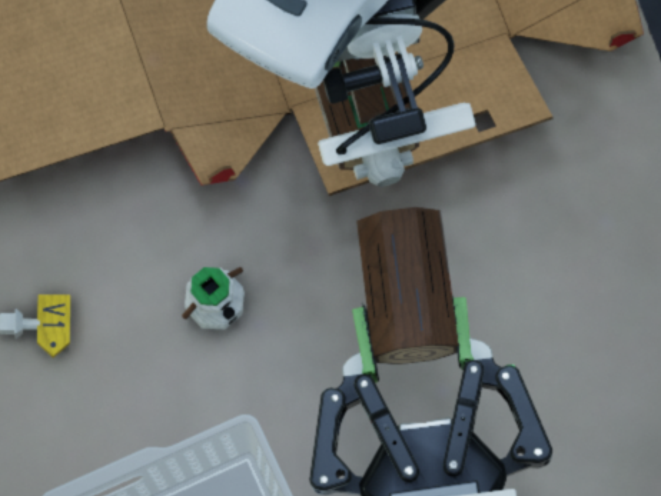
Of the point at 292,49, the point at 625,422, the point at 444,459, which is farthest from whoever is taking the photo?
the point at 625,422

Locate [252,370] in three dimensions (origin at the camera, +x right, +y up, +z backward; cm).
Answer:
(-5.3, -8.3, -153.2)

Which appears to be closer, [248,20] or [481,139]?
[248,20]

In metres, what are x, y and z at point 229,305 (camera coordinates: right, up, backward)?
(-0.068, -0.038, -1.517)

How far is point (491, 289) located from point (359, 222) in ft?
0.788

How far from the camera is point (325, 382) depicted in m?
1.528

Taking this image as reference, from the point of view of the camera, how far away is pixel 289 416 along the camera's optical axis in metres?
1.523

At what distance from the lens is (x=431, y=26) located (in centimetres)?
113.5

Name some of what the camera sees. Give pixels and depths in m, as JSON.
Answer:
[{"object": "snowman", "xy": [212, 299], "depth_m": 1.494}, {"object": "yellow tag", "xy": [49, 306], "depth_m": 1.539}, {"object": "wooden log", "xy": [414, 335], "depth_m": 1.294}]

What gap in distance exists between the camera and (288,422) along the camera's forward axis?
4.992ft

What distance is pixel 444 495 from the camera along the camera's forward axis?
49.13 inches

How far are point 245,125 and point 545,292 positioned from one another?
23.6cm

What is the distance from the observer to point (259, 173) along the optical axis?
156.9cm

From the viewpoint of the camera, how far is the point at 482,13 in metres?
1.592

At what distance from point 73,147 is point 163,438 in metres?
0.204

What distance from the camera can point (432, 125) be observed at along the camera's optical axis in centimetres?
114.9

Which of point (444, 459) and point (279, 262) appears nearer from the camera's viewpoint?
point (444, 459)
